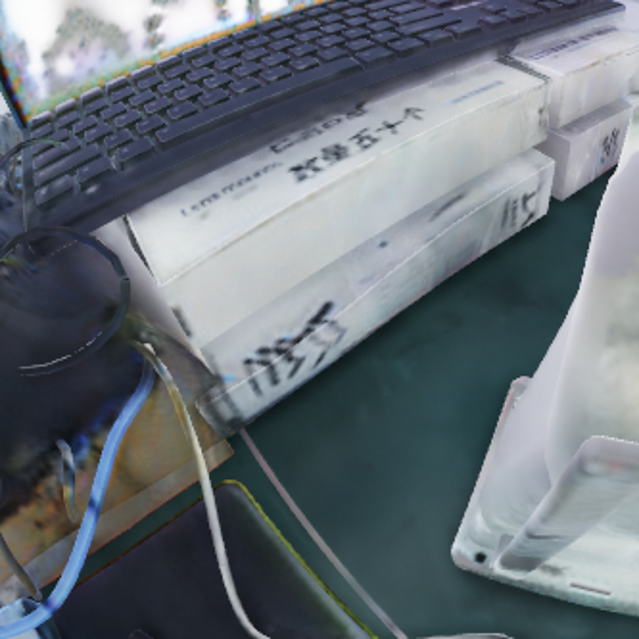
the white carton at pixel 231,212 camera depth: 9in
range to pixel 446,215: 10in
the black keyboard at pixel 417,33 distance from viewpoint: 11in
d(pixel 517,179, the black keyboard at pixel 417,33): 5in
